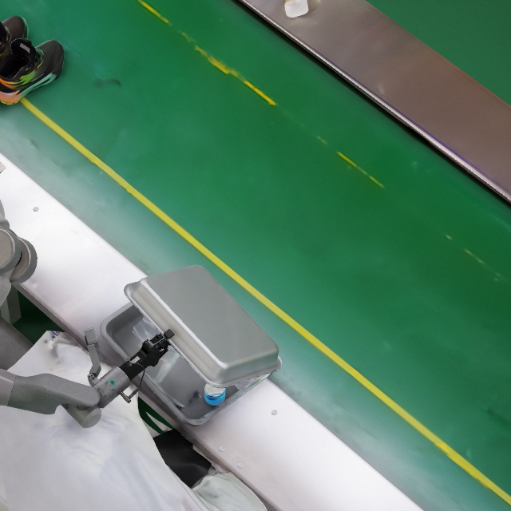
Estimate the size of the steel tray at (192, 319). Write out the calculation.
True size ≈ 33.9 cm
Edges: (158, 273), (255, 378)
Size in the image = √((255 − 158)² + (378 − 273)²) = 143 px
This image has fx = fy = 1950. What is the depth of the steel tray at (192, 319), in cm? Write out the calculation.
Depth = focal length × true size ÷ size in the image = 1950 × 33.9 ÷ 143 = 462.3 cm
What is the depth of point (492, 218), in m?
4.943
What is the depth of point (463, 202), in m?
4.969
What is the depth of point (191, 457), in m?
4.542
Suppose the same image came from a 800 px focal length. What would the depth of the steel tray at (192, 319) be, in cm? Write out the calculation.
Depth = focal length × true size ÷ size in the image = 800 × 33.9 ÷ 143 = 189.7 cm
